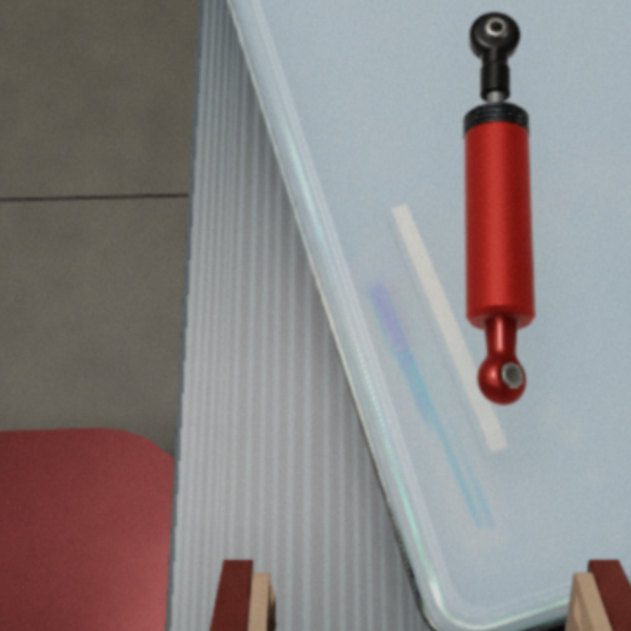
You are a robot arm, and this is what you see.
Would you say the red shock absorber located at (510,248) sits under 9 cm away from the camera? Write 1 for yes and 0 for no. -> 0
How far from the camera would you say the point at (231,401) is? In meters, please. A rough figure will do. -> Depth: 0.22 m.
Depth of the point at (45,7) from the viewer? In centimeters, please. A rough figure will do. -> It's 116 cm away.
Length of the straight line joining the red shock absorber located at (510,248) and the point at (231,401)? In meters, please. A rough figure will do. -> Just about 0.08 m.
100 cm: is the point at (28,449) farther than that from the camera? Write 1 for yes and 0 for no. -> 0
